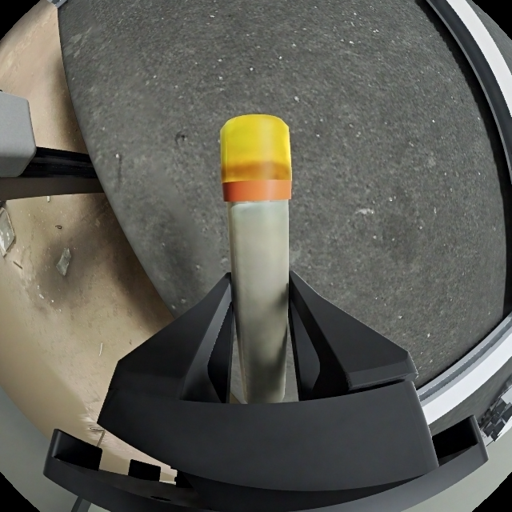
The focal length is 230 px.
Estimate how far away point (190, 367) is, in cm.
4.6
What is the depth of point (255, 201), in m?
0.08
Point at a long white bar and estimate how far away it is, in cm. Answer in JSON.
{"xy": [467, 373], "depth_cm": 21.4}
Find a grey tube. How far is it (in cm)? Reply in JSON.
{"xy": [258, 312], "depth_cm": 9.4}
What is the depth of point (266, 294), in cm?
9.2
